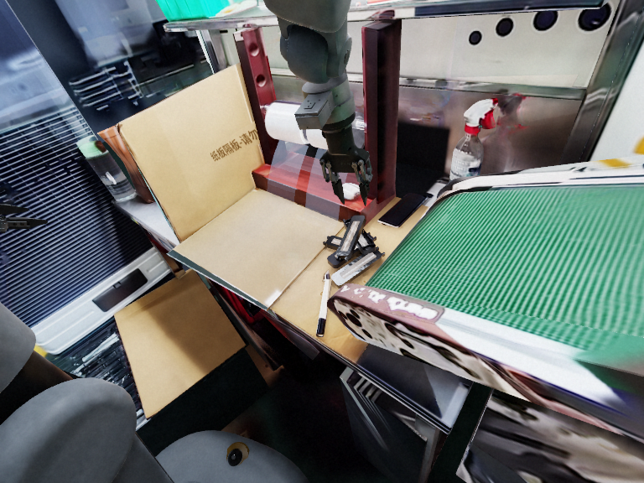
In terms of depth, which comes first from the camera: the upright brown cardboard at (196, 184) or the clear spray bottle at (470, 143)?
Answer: clear spray bottle
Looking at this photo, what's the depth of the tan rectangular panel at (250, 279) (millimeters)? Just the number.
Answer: 684
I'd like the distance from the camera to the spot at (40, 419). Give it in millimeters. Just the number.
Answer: 294
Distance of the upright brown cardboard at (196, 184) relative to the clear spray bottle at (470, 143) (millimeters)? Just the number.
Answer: 660
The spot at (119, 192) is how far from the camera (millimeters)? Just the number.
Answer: 1035
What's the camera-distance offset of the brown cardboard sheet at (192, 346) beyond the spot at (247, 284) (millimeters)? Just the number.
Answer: 379
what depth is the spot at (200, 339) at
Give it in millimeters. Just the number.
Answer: 1070
